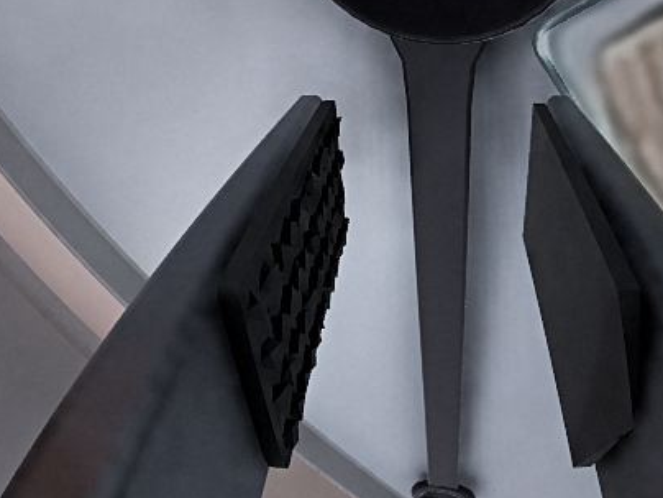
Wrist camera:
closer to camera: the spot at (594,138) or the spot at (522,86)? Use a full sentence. Comparing how far the spot at (594,138) and the spot at (522,86) are from the camera, the nearer is the spot at (594,138).
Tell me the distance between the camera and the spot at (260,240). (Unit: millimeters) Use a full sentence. The distance from the camera to the spot at (260,240) comes out to 52 mm.
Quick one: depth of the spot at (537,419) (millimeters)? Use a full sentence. The distance from the camera to the spot at (537,419) comes out to 145 mm.
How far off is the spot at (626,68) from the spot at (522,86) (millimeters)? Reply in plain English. Straight-line distance, the spot at (522,86) to the spot at (626,68): 18 mm.
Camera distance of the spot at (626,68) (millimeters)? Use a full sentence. In camera coordinates, the spot at (626,68) has a depth of 82 mm.
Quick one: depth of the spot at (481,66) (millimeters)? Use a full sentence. Relative to the camera, the spot at (481,66) sits at a depth of 92 mm.
